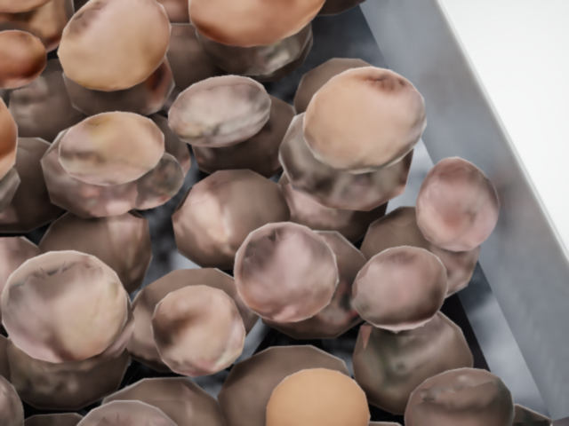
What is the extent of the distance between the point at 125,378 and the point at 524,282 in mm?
119

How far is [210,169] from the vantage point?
1.277 feet

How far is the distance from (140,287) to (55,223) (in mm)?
32

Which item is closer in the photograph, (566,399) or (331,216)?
(566,399)

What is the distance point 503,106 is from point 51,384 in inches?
5.79

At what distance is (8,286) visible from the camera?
0.32 metres

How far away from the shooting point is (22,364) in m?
0.34

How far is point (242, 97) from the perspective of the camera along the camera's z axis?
36.4 centimetres

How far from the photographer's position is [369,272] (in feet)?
1.11

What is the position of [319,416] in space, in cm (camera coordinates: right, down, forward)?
(0.9, 5.3, 32.1)

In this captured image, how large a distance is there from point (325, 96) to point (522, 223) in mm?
66

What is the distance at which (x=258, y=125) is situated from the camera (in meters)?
0.37

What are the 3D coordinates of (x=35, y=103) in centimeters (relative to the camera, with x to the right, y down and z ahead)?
(-7.8, -3.5, 39.0)

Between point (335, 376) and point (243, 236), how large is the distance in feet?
0.19

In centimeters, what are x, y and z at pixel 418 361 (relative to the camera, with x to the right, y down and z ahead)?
(3.7, 4.1, 34.0)

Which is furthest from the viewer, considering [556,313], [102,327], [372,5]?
[372,5]

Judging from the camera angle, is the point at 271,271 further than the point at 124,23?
No

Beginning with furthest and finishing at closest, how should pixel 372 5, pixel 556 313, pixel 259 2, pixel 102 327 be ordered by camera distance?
pixel 372 5 > pixel 259 2 > pixel 556 313 > pixel 102 327

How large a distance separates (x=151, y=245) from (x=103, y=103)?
0.156ft

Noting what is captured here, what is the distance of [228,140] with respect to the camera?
0.37 m

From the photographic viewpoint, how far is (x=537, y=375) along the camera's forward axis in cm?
36.5

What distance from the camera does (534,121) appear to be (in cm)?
34.7

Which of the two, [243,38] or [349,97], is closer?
[349,97]
